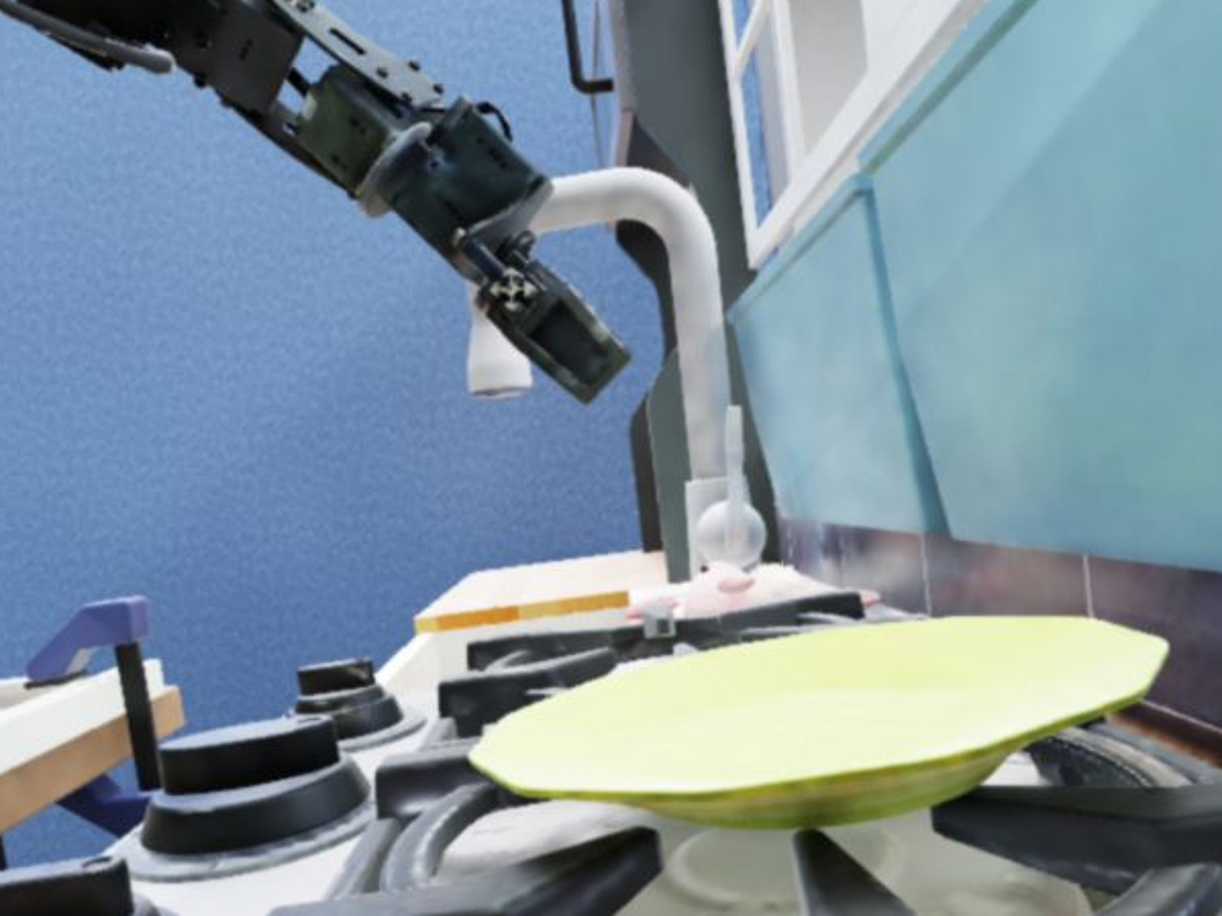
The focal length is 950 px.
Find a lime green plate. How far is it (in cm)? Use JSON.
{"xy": [651, 731], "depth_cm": 15.5}
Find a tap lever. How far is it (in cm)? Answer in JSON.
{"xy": [739, 539], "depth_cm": 47.2}
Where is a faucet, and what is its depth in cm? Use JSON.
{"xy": [639, 190], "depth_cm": 50.1}
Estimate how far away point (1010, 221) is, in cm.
20.8
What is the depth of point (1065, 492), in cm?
21.5
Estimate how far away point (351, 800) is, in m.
0.20
